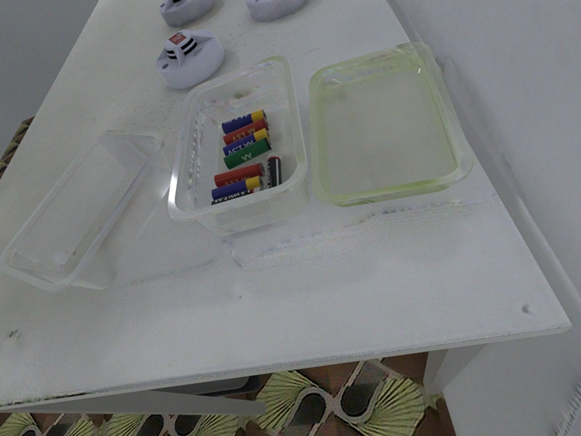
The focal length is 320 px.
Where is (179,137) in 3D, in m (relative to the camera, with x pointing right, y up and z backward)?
(-0.104, 0.075, -0.297)

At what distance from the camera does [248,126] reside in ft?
1.087

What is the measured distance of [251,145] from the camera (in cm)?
31.5

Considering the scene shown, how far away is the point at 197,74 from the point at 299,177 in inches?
11.58

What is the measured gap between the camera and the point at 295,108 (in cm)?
26.4

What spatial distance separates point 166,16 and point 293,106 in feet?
1.459

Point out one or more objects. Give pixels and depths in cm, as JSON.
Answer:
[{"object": "green battery", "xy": [243, 152], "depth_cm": 31.4}, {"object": "white smoke detector", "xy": [207, 53], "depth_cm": 42.2}, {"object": "clear plastic box", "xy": [109, 222], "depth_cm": 27.2}]

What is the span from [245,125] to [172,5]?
1.237ft

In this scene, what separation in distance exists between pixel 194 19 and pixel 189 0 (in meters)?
0.027

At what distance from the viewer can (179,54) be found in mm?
421

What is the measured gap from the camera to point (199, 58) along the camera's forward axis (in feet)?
1.371

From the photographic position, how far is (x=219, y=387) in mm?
965

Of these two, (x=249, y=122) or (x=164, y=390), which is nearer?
(x=249, y=122)

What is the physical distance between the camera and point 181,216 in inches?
9.53

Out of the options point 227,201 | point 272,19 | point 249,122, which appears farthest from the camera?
point 272,19

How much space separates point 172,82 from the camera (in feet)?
1.439

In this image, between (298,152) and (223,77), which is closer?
(298,152)

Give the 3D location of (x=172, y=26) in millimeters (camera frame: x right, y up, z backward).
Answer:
(-210, 342, -568)
